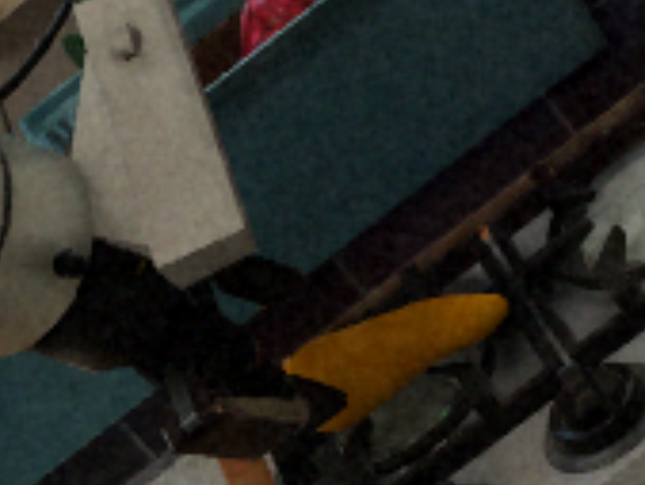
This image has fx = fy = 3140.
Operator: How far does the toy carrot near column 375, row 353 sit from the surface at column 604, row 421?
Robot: 0.12 meters.
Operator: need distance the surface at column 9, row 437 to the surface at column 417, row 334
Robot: 0.23 meters.
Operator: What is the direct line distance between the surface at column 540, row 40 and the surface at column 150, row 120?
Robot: 0.31 meters.
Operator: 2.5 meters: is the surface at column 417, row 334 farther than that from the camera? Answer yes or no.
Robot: No.
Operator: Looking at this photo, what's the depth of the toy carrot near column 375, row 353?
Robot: 1.39 meters.
